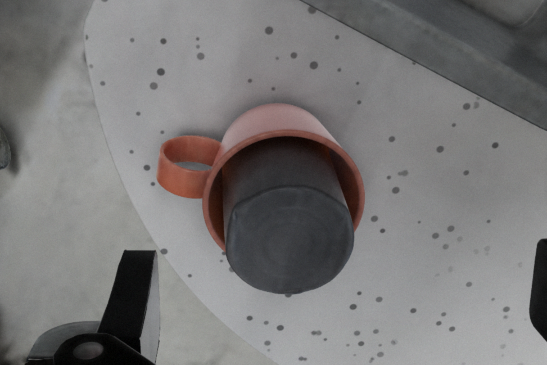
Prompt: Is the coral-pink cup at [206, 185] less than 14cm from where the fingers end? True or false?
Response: true

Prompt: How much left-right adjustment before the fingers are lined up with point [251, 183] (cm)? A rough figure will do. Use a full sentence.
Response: Seen from the wrist camera, point [251, 183] is offset from the fingertips by 2cm to the left.

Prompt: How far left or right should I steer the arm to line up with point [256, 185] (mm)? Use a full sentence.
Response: The off-center distance of point [256, 185] from the gripper centerline is 17mm to the left.

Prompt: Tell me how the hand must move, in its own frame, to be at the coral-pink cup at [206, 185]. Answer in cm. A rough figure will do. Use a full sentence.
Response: In the end effector's own frame, reaching the coral-pink cup at [206, 185] takes a move of 3cm to the left, 1cm down and 7cm forward.

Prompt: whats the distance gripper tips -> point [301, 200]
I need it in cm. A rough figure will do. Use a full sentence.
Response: The distance from the fingertips to point [301, 200] is 5cm.

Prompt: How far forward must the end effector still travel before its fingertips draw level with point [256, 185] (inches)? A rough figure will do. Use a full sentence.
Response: Along where the gripper points, the separation between its tips and point [256, 185] is 2in.

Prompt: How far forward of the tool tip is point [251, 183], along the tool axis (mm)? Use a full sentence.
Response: The axial distance from the jaws to point [251, 183] is 59mm.

